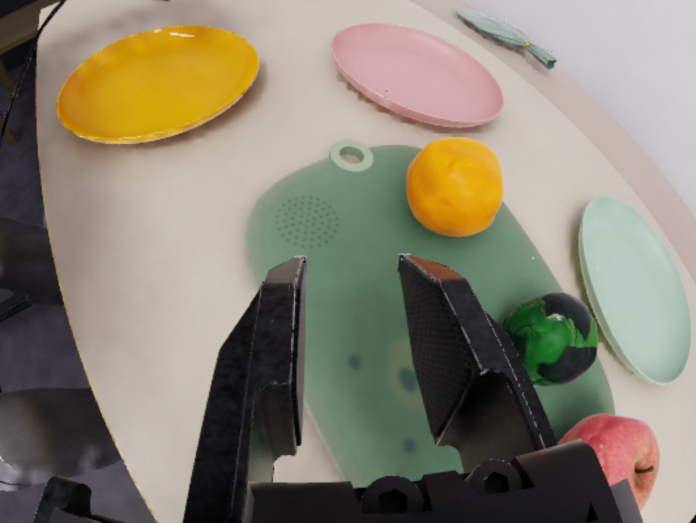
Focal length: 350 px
How far ahead, along the approach direction, is the yellow plate near [150, 72] from the gripper fingers? Answer in a sentence. Along the gripper's pointing direction, the yellow plate near [150, 72] lies ahead of the fingertips by 26.0 cm.
Is the light green plate near [632, 251] less than 50 cm from the gripper's fingertips? Yes
Tell me which way, left or right, the TCP should go for the orange fruit. Answer in a sentence. For alignment with the orange fruit, the direction of travel is right.
how far in front of the tool tip is the pink plate near [421, 62], along the approach
Answer in a sentence. Along where the gripper points, the separation between its tips and the pink plate near [421, 62] is 33.1 cm.
How far apart sideways are the gripper tips and the pink plate near [421, 62], and in what direction? Answer in a sentence. The lateral move that lines the hand up with the pink plate near [421, 62] is 11.7 cm right.
The yellow plate near [150, 72] — left of the gripper or not? Yes
Which is closer to your fingertips, point [80, 268] or point [500, 149]? Answer in a sentence. Checking point [80, 268] against point [500, 149], the one nearer my gripper is point [80, 268].
